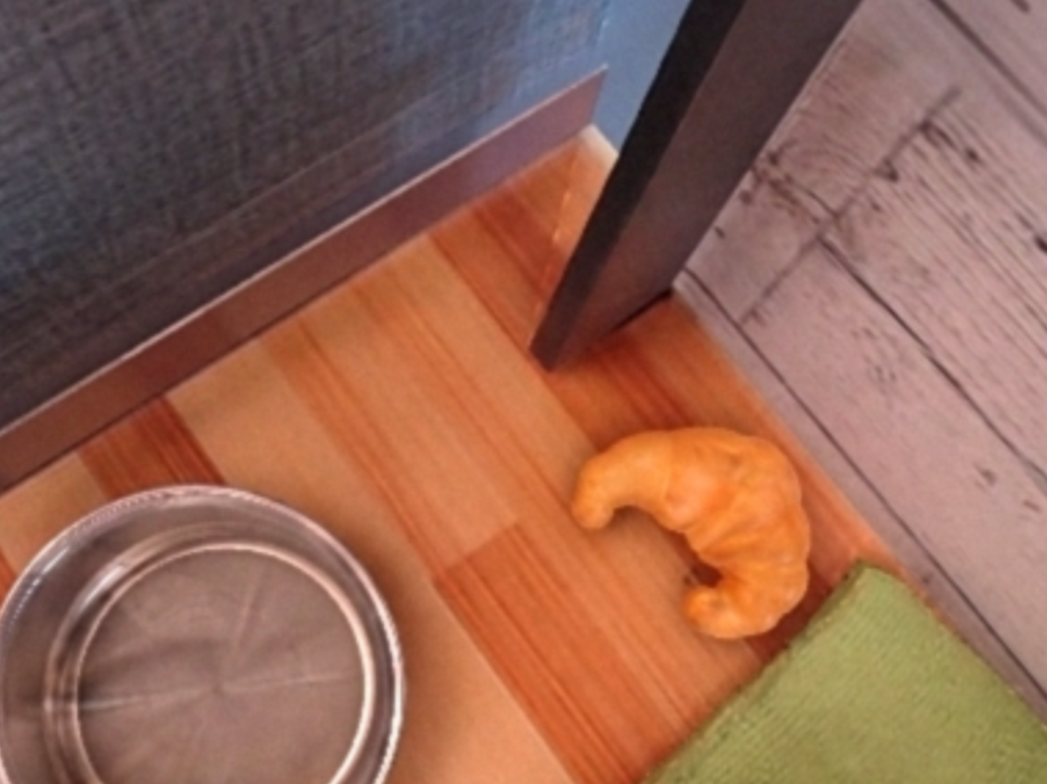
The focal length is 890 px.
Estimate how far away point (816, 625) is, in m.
0.238
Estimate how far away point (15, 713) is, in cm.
21.1
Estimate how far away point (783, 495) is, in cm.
22.6
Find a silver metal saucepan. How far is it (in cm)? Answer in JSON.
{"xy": [133, 680], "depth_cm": 23.4}
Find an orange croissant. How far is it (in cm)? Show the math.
Position in the image: (727, 520)
Edge pixels: (627, 438), (800, 598)
Span in the image = sqrt((800 - 627)**2 + (598 - 438)**2) = 236 px
Actual span ~ 6.0 cm
Depth = focal length * actual span / span in the image = 890 * 6.0 / 236 = 22.6 cm
